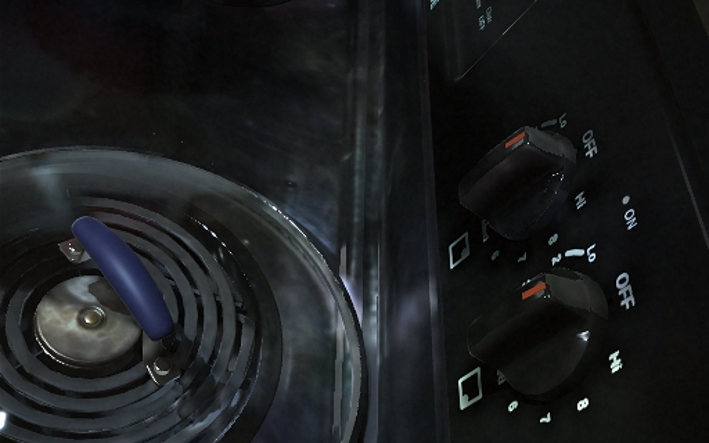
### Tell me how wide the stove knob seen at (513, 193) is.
roughly 3.7cm

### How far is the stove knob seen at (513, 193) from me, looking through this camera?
33.9cm, roughly.

